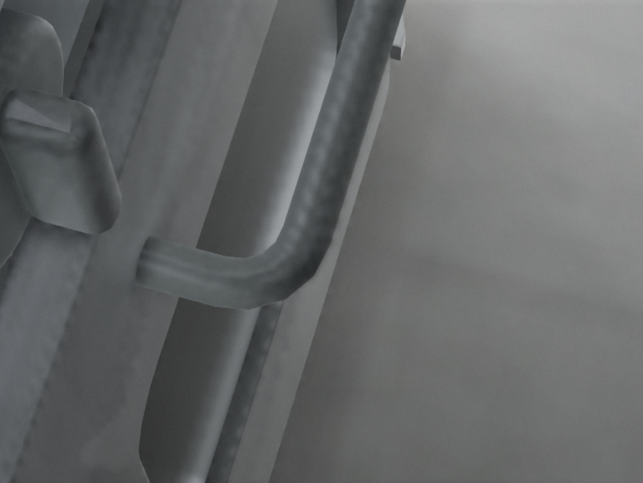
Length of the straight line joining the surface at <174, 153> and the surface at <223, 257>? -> Around 2.0 centimeters, point to point.
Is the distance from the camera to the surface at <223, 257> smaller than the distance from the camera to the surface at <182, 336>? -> yes
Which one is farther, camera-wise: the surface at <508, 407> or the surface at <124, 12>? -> That would be the surface at <508, 407>.
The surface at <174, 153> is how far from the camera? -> Around 35.1 centimeters.
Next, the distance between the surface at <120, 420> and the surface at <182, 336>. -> ~7.5 centimeters
